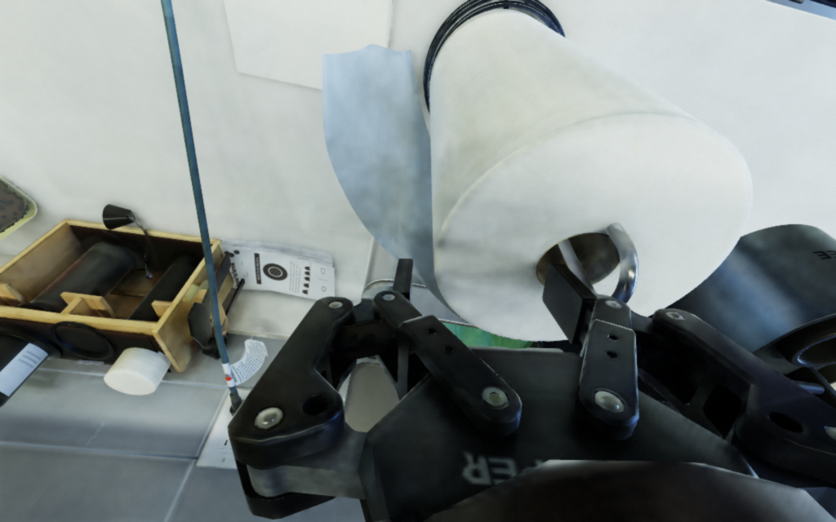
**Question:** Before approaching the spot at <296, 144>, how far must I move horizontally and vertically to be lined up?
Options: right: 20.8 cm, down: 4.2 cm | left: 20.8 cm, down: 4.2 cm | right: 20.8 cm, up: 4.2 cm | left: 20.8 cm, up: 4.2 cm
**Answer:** left: 20.8 cm, up: 4.2 cm

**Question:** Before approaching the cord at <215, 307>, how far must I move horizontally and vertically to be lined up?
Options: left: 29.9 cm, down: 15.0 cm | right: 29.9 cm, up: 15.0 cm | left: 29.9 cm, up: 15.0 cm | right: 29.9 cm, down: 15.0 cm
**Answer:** left: 29.9 cm, down: 15.0 cm

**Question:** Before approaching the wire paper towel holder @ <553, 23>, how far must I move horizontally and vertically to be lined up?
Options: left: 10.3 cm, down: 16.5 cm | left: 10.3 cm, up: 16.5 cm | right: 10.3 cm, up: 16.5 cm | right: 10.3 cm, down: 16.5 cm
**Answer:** right: 10.3 cm, up: 16.5 cm

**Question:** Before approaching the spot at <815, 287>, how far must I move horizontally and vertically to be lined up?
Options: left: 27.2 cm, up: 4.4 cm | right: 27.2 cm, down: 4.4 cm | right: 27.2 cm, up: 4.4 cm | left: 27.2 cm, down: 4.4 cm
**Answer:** right: 27.2 cm, down: 4.4 cm

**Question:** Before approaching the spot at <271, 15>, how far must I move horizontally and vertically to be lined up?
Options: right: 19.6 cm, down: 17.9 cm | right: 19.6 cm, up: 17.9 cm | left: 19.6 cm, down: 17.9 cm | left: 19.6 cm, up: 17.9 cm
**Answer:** left: 19.6 cm, up: 17.9 cm

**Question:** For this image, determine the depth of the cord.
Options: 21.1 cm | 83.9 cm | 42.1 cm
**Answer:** 42.1 cm

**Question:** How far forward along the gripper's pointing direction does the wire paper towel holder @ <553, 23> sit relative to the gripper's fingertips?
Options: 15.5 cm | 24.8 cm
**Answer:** 24.8 cm

